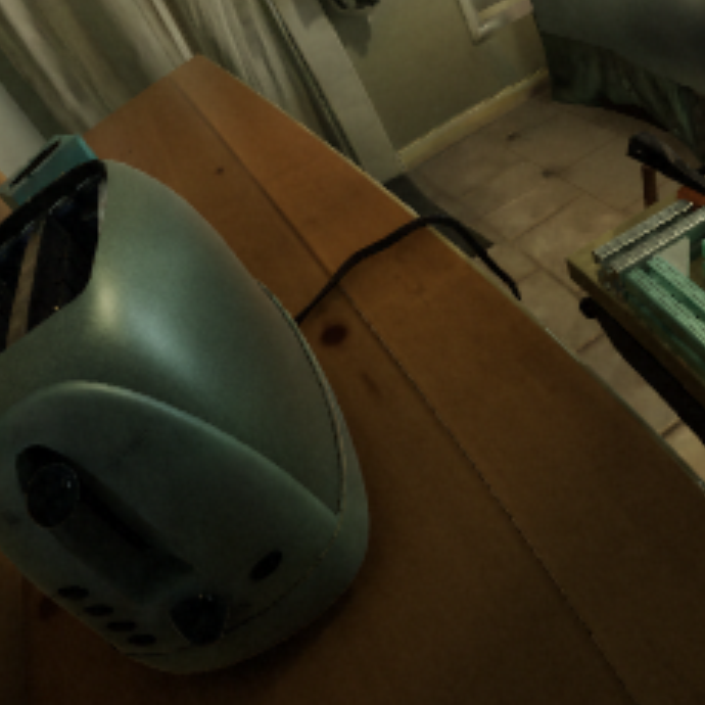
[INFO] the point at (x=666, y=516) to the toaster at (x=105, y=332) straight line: 9.6 inches.
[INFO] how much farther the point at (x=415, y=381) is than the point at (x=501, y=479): 2.7 inches.
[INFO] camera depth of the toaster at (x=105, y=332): 8.4 inches.
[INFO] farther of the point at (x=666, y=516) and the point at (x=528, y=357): The point at (x=528, y=357).
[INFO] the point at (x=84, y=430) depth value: 7.9 inches.
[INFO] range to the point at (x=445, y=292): 16.3 inches.
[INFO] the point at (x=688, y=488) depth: 10.2 inches.
